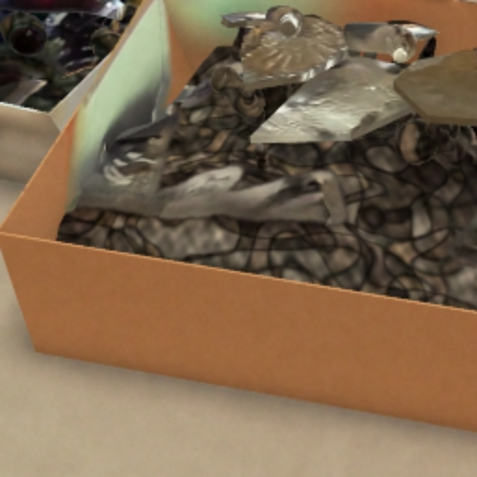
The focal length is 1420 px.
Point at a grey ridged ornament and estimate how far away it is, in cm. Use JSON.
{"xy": [266, 47], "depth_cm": 89.7}
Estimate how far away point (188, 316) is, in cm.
81.7
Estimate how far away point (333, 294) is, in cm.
77.1
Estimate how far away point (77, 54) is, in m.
1.003
